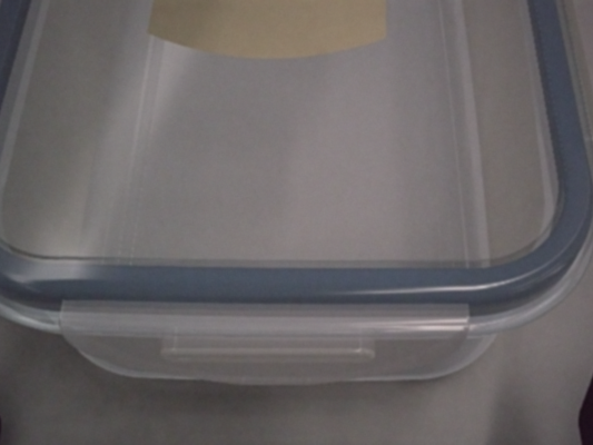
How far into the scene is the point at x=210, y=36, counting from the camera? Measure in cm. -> 11.2 cm
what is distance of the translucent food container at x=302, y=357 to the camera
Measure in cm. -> 9.6 cm
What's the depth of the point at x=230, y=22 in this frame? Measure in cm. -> 11.3 cm
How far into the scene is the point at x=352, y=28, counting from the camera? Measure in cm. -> 11.2 cm
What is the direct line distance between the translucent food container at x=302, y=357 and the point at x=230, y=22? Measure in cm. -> 5.2 cm
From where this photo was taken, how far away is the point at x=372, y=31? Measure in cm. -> 11.2 cm
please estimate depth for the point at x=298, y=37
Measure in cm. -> 11.1 cm
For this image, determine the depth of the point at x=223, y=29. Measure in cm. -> 11.2 cm
